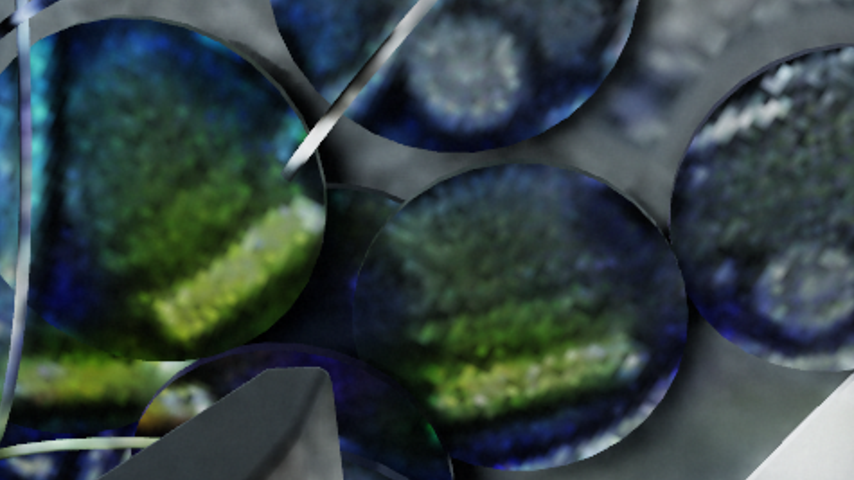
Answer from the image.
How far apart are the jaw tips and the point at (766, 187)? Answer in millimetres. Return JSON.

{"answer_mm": 52}

